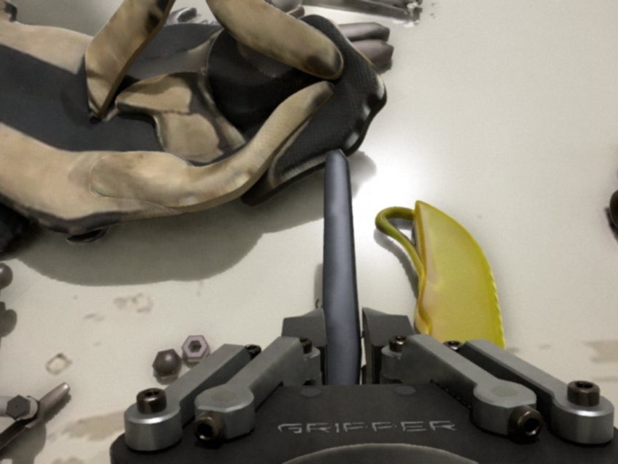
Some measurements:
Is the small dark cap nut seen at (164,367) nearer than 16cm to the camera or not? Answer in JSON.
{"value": false}

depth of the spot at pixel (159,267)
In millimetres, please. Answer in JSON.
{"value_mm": 288}

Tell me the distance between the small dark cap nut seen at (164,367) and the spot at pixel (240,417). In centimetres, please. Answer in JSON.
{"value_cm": 15.2}

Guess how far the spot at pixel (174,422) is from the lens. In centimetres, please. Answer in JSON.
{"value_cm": 11.4}

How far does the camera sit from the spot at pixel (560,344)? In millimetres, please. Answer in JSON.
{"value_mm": 267}

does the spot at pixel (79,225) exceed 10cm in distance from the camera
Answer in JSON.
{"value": true}

